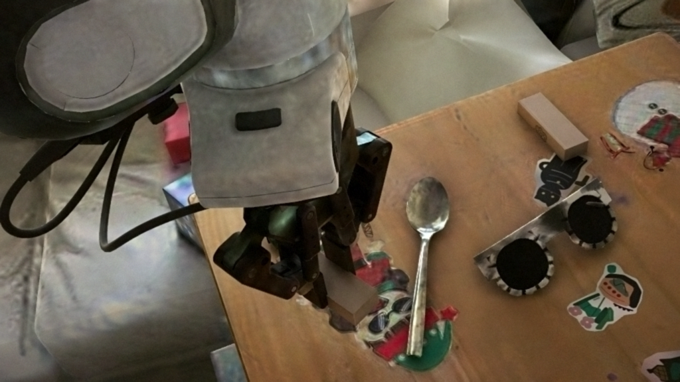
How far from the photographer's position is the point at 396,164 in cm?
69.5

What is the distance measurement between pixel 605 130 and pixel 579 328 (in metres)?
0.215

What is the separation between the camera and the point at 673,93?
0.716 metres

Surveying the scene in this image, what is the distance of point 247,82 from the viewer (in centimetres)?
34.4

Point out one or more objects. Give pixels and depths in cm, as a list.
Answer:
- wooden block [350, 305]: 50.7 cm
- metal spoon [425, 211]: 64.7 cm

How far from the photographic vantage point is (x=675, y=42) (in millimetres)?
766

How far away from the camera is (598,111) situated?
71.1 cm

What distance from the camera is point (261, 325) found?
0.593m

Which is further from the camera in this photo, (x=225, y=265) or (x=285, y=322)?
(x=285, y=322)

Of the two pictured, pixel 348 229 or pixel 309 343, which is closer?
pixel 348 229

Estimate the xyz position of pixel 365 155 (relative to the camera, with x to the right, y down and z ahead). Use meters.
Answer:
(0.016, -0.022, 0.479)

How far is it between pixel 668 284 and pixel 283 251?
0.298m

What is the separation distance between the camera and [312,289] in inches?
20.76

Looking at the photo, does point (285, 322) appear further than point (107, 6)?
Yes

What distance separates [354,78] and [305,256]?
0.131m

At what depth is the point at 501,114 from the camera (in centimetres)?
72.3

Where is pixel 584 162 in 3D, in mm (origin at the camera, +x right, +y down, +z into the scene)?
(214, -25, 670)

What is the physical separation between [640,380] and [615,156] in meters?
0.218
